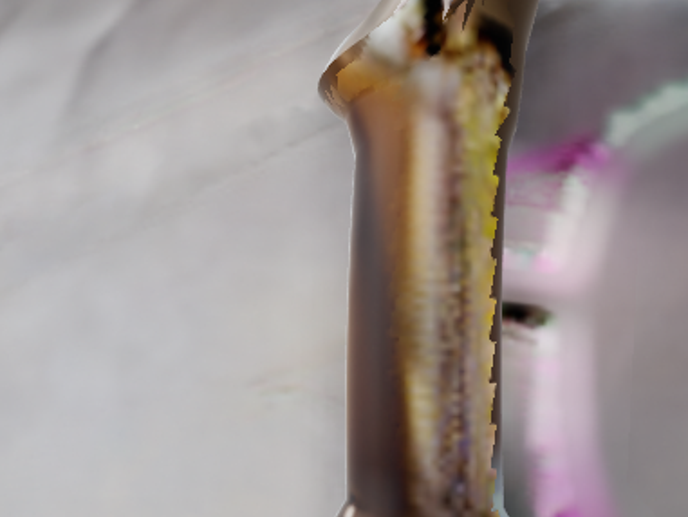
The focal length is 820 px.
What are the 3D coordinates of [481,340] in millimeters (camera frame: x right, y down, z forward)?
(21, 12, 123)

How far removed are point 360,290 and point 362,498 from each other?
0.107 feet

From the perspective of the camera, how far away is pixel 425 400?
0.120 m

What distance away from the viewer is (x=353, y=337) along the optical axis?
0.433 feet

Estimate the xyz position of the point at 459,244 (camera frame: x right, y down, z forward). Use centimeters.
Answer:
(1.8, -0.2, 12.3)

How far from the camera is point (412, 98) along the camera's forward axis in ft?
0.411

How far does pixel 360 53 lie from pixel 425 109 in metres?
0.013

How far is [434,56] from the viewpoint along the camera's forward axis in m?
0.122

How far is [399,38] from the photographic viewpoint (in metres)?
0.121

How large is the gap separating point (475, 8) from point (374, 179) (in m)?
0.030

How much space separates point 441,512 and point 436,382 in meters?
0.019

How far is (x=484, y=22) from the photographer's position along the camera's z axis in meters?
0.123

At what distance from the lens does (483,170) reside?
12.6 cm

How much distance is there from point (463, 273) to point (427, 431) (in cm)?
2.4

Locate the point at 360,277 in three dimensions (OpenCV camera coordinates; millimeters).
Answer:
(3, 3, 131)

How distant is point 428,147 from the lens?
125mm

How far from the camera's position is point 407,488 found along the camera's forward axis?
0.120 meters
